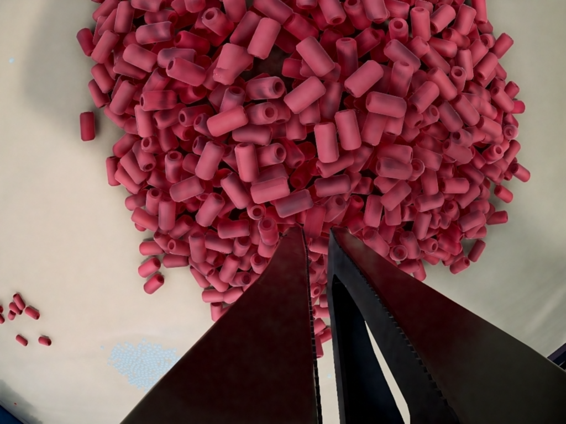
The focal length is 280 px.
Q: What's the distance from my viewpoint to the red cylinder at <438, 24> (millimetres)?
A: Looks like 63 mm.
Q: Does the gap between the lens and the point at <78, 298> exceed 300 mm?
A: no
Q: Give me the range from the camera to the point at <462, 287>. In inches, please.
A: The camera is 5.0 in from the point at <462, 287>.
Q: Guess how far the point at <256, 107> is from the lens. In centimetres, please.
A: Its depth is about 7.0 cm.
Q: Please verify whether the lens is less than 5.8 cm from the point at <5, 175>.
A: no
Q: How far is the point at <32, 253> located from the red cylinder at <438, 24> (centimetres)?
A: Estimated: 20.1 cm.
